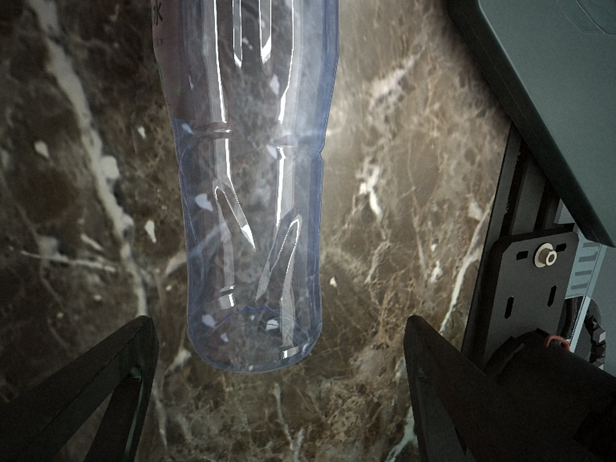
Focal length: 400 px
**Could you estimate how far the clear bluish plastic bottle at x=249, y=277 is from the fingertips of the gripper in centimeters? Roughly is fine. Use a full sentence.**
The gap from the gripper tips to the clear bluish plastic bottle at x=249, y=277 is around 2 cm.

**Distance between end-effector fingertips and point x=51, y=117 in centimeters? Roughly is fine. Use a full sentence.**
Point x=51, y=117 is located 10 cm from the end effector's fingertips.

**From the fingertips, how far forward (along the gripper axis) is point x=431, y=10 in centimeters? Roughly is fine. Use a full sentence.**
The approach-axis offset between the TCP and point x=431, y=10 is 12 cm.

**What is the current distance between the fingertips and point x=128, y=132 in centimeters? Roughly is fine. Use a full sentence.**
The distance separating point x=128, y=132 from the fingertips is 9 cm.

